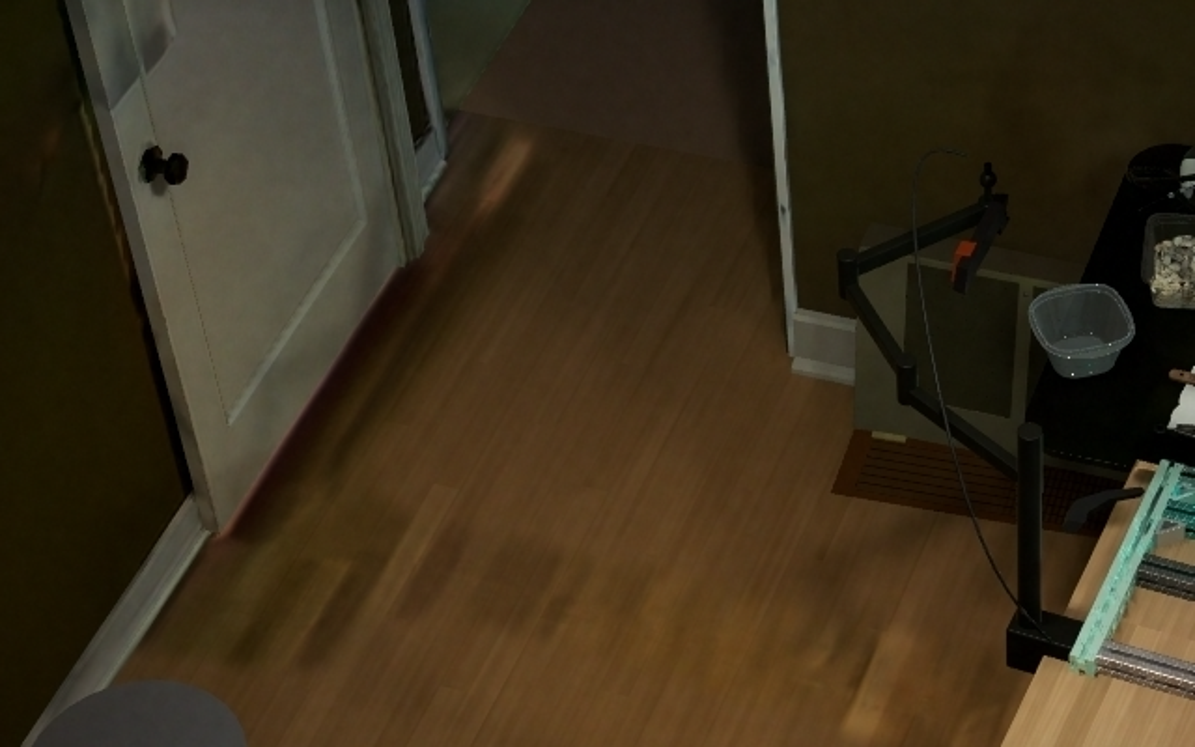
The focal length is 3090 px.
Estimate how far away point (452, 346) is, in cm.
637.0
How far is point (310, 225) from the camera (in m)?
6.144
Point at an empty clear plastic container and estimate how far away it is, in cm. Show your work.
Pixel: (1093, 318)
Edges: (1063, 285), (1106, 371)
Size in the image = sqrt((1106 - 1063)**2 + (371 - 285)**2) = 96 px
Actual size ~ 16.3 cm
Distance from the camera = focal length * actual size / size in the image = 3090 * 16.3 / 96 = 524.7 cm
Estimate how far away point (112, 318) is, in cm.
556.2
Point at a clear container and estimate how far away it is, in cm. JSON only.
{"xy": [1158, 223], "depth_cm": 526.0}
